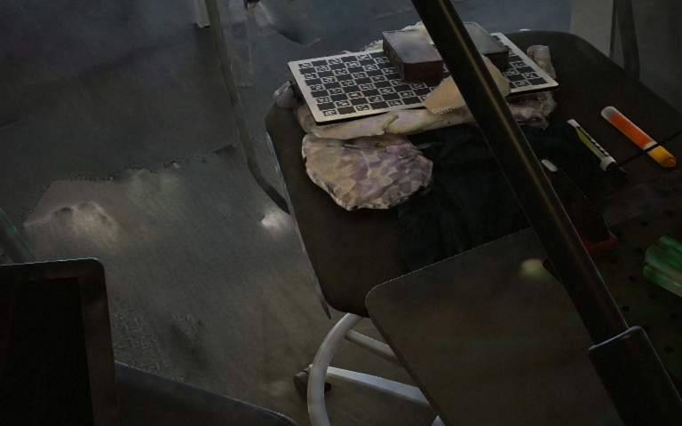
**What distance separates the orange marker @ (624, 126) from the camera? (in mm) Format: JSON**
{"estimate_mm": 1134}

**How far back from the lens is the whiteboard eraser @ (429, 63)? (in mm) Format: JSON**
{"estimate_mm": 1196}

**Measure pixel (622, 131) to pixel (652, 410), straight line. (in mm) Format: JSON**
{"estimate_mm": 793}

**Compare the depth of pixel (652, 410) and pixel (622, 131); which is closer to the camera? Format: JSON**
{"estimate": "pixel (652, 410)"}

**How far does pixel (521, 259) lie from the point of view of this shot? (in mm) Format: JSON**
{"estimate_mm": 812}

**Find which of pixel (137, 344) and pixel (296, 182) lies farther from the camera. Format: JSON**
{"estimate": "pixel (137, 344)"}

